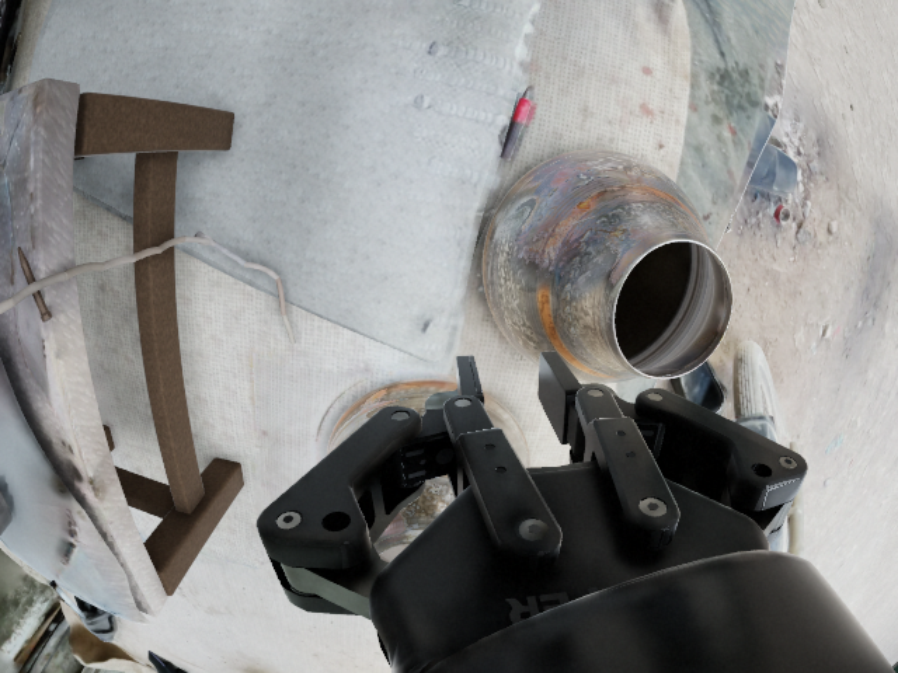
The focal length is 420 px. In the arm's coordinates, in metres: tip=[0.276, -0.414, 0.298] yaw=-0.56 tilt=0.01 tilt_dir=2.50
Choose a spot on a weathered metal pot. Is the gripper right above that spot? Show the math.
Weathered metal pot: pixel (582, 295)
Spot straight below the gripper: (465, 262)
Gap right in the image ≈ 0.083 m
Gap up in the image ≈ -0.007 m
Image right, in the arm's axes = (cos(yaw), sin(yaw)) = (cos(-0.56), sin(-0.56)) = (0.847, -0.531)
Image up, in the arm's axes = (-sin(yaw), cos(yaw)) = (0.531, 0.847)
Move = gap right * image right + gap up * image up = 0.083 * (0.847, -0.531) + (-0.007) * (0.531, 0.847) = (0.067, -0.050) m
New position = tip + move = (0.276, -0.414) + (0.067, -0.050) = (0.343, -0.464) m
Length of the move = sqrt(0.067^2 + (-0.050)^2) = 0.084 m
Lined up (within 0.02 m)? 0.084 >= 0.02, so no
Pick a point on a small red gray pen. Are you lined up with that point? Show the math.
Small red gray pen: pixel (522, 101)
Spot straight below the gripper: (465, 262)
Gap right in the image ≈ 0.064 m
Gap up in the image ≈ 0.165 m
Image right, in the arm's axes = (cos(yaw), sin(yaw)) = (cos(-0.56), sin(-0.56)) = (0.847, -0.531)
Image up, in the arm's axes = (-sin(yaw), cos(yaw)) = (0.531, 0.847)
Move = gap right * image right + gap up * image up = 0.064 * (0.847, -0.531) + 0.165 * (0.531, 0.847) = (0.142, 0.106) m
New position = tip + move = (0.276, -0.414) + (0.142, 0.106) = (0.418, -0.308) m
Length of the move = sqrt(0.142^2 + 0.106^2) = 0.177 m
Lined up (within 0.02 m)? 0.177 >= 0.02, so no
